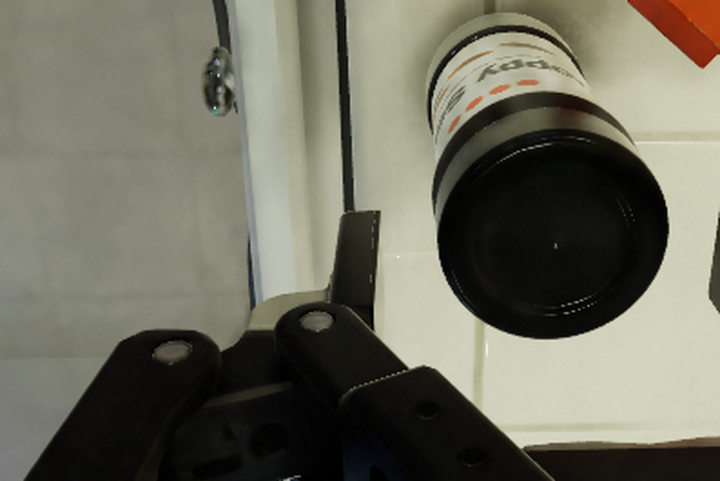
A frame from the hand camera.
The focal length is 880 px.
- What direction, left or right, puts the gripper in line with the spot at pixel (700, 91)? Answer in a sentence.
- The spot at pixel (700, 91) is positioned to the gripper's right.
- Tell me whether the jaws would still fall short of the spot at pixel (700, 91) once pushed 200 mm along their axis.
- No.
